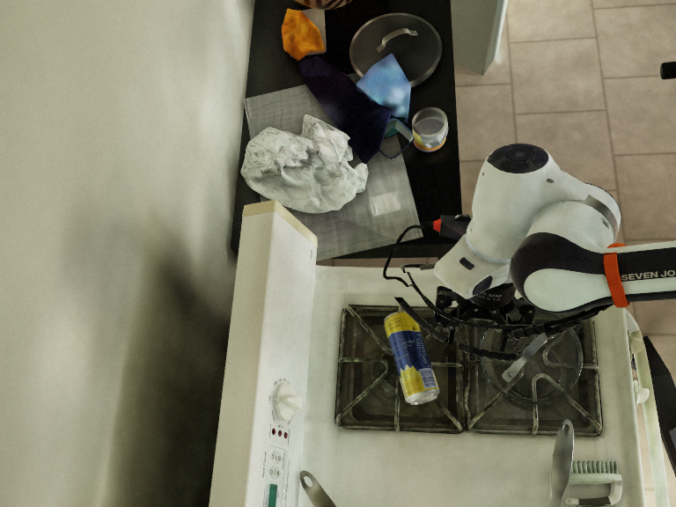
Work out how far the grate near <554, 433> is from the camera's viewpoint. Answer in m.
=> Depth: 1.15 m.
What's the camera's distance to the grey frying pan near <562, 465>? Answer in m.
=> 1.03 m, roughly.
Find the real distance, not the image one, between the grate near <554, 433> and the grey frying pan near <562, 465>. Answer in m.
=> Around 0.13 m.
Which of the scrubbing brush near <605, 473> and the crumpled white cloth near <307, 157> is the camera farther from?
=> It would be the crumpled white cloth.
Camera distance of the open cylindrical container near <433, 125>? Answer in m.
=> The camera is 1.58 m from the open cylindrical container near <433, 125>.
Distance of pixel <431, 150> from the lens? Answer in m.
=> It's about 1.57 m away.
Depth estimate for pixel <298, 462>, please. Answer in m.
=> Its depth is about 1.05 m.
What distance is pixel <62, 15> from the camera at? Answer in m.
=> It's roughly 0.89 m from the lens.
